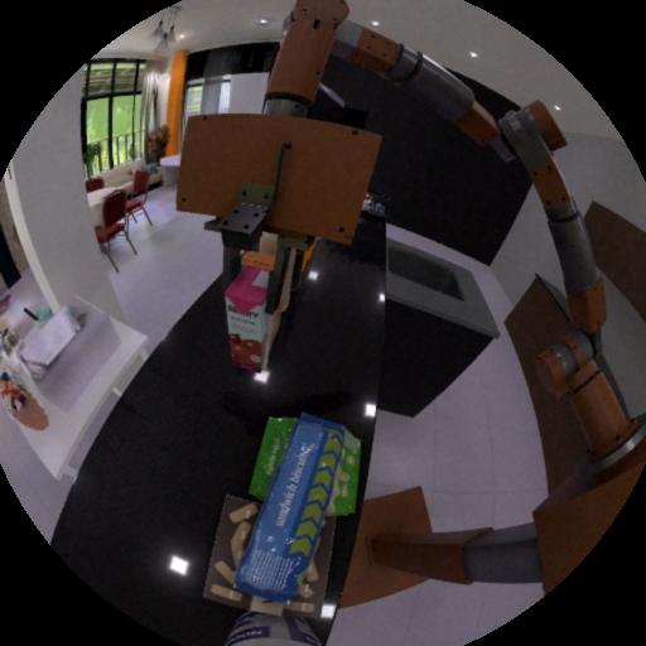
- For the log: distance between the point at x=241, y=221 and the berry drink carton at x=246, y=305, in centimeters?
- approx 8.2 centimetres
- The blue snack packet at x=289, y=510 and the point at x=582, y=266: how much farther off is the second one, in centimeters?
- 6.3 centimetres behind.
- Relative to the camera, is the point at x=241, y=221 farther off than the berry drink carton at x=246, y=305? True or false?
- false
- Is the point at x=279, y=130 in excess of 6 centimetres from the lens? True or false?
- true
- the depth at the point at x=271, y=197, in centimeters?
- Its depth is about 15.9 centimetres.
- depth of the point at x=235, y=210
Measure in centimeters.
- The point at x=235, y=210 sits about 15.4 centimetres away.
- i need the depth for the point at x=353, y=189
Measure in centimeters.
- The point at x=353, y=189 sits about 15.2 centimetres away.
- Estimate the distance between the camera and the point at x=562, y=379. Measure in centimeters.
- 26.0 centimetres from the camera.
